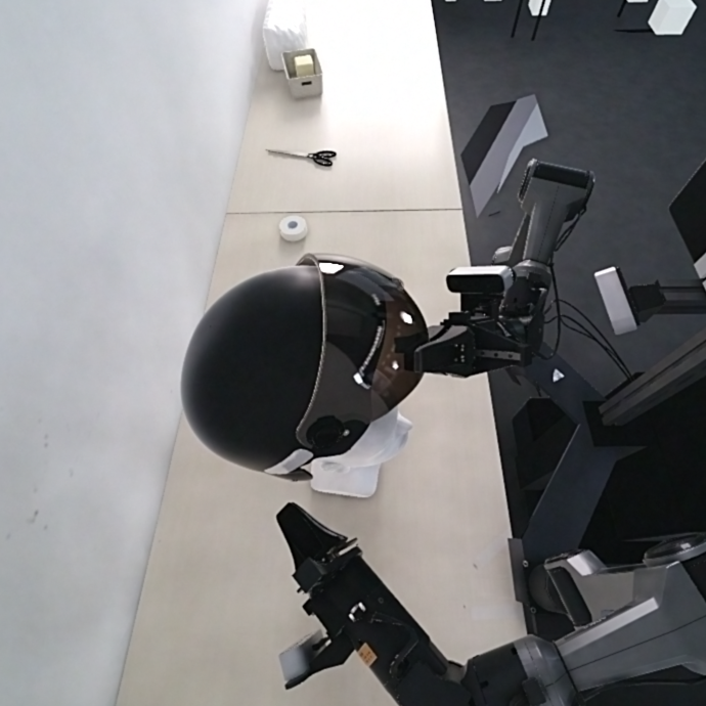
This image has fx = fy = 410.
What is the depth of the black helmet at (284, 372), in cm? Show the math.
True span ≈ 24.5 cm
Edges: (206, 447), (391, 273)
Span in pixels = √((391 - 206)² + (447 - 273)²) = 254 px
Distance from the camera = focal length · true span / span in pixels = 410 · 24.5 / 254 = 39.5 cm
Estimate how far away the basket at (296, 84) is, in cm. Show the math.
True span ≈ 12.8 cm
Edges: (286, 77), (322, 68)
Span in pixels = √((322 - 286)² + (77 - 68)²) = 37 px
Distance from the camera = focal length · true span / span in pixels = 410 · 12.8 / 37 = 141.8 cm
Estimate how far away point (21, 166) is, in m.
0.507
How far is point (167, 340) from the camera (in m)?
0.855
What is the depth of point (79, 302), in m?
0.602
